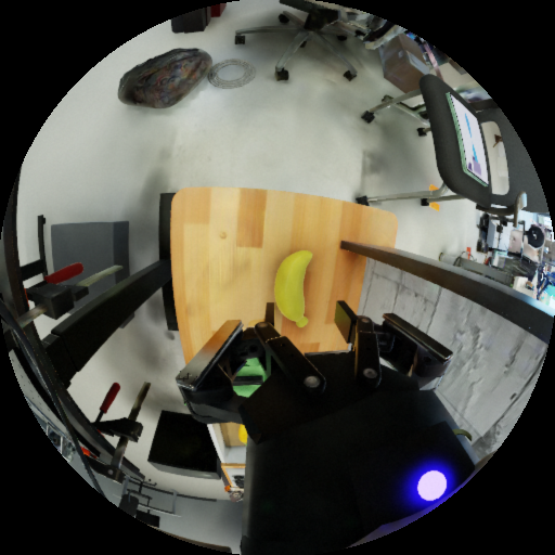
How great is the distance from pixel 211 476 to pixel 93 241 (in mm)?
1399

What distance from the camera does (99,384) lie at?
2.811 feet

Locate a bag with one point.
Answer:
(177, 88)

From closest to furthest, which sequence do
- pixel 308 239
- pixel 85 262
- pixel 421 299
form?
pixel 421 299, pixel 308 239, pixel 85 262

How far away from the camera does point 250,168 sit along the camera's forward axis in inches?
26.81

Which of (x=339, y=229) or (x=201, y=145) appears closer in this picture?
(x=339, y=229)

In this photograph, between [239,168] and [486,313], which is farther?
[239,168]

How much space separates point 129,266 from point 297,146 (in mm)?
911

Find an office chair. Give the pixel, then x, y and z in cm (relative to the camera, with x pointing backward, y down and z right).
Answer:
(284,76), at (-51.6, -88.6, 3.1)

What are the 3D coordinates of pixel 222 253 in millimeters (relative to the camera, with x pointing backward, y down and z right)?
(-206, -27, -61)

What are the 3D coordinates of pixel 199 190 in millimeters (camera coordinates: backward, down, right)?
(-182, -94, -84)

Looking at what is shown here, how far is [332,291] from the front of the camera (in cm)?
24.1

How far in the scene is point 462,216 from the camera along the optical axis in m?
0.915

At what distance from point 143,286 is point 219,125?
2.258 ft

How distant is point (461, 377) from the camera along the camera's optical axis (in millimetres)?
90

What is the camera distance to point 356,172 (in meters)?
0.743

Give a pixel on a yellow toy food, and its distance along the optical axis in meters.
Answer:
(288, 295), 0.198 meters

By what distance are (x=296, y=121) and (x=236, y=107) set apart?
0.266 metres

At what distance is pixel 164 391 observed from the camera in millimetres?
935

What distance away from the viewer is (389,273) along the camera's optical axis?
19.7 centimetres
